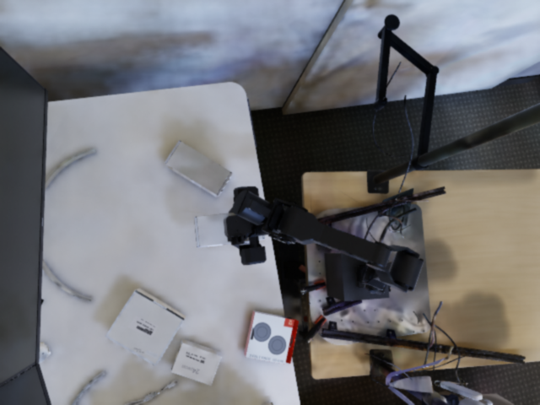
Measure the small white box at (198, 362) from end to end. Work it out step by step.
Actual span ≈ 11.2 cm
Edges: (176, 355), (216, 369)
Span in the image = √((216 - 176)² + (369 - 355)²) = 42 px
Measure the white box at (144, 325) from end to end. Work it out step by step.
Actual span ≈ 14.8 cm
Edges: (120, 311), (170, 341)
Span in the image = √((170 - 120)² + (341 - 311)²) = 58 px
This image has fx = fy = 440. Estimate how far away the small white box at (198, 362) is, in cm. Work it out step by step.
Distance = focal length × actual span / span in the image = 440 × 11.2 / 42 = 117.3 cm
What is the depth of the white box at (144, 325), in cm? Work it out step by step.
Distance = focal length × actual span / span in the image = 440 × 14.8 / 58 = 112.3 cm
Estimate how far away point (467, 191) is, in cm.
158.7
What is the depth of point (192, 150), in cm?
120.7
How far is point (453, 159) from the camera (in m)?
2.418
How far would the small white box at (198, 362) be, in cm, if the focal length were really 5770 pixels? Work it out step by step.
Distance = focal length × actual span / span in the image = 5770 × 11.2 / 42 = 1538.7 cm
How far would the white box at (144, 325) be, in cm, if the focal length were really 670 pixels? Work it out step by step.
Distance = focal length × actual span / span in the image = 670 × 14.8 / 58 = 171.0 cm
